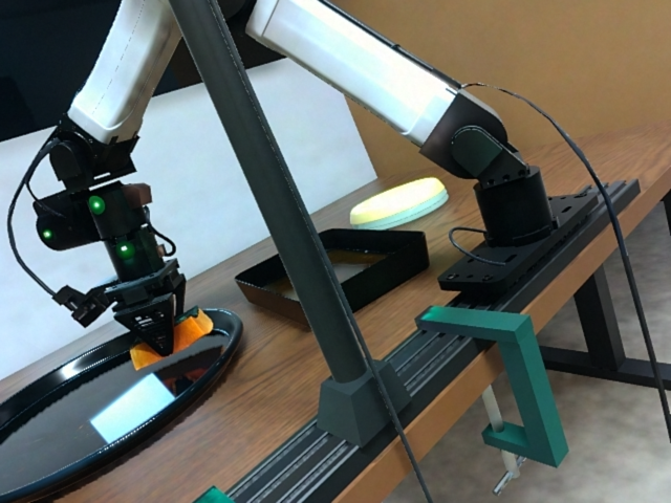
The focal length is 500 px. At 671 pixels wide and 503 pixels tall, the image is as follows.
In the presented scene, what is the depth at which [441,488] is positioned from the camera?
1272 millimetres

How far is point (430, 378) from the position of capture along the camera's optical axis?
36.7cm

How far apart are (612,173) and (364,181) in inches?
30.00

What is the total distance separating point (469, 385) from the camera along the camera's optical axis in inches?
15.30

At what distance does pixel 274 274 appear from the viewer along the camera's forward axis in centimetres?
78.7

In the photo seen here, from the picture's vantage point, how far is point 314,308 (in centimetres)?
31.8

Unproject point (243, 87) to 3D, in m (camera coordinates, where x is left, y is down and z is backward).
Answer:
(0.052, -0.093, -0.286)

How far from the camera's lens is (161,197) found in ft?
3.444

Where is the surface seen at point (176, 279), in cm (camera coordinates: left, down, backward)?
(19.8, 3.5, -62.7)

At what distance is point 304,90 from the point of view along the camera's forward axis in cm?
127.6

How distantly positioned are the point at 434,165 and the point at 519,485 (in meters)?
0.796

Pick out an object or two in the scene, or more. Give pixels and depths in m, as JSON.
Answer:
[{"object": "pale green plate", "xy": [424, 206], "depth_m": 0.856}, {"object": "yellow plate", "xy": [365, 213], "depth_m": 0.882}]

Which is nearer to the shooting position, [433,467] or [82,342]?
[82,342]

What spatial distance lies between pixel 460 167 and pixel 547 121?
2.157ft

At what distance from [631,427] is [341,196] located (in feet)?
3.020

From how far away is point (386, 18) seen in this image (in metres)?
1.148

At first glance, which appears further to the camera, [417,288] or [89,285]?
[89,285]

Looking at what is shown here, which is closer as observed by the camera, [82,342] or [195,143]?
[82,342]
